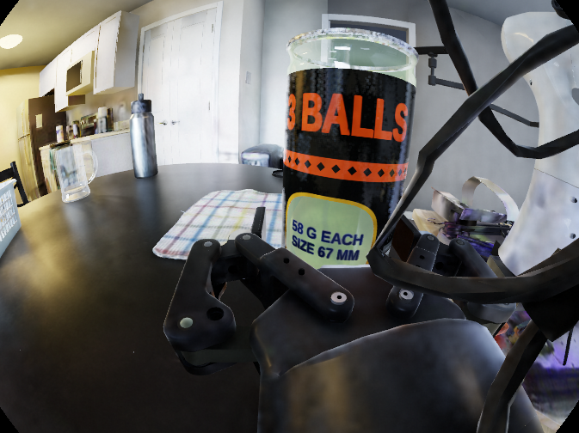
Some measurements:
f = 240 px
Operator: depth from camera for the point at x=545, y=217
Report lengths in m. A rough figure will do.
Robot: Depth: 0.17m.
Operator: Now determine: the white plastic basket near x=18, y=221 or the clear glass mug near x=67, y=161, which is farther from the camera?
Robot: The clear glass mug, I'd say.
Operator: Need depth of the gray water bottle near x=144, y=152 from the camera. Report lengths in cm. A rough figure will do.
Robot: Approximately 63cm.
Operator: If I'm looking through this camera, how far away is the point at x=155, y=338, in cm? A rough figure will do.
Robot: Depth: 17cm.
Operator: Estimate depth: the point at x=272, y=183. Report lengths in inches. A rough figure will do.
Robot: I'd estimate 25in.
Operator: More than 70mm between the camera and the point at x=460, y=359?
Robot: No
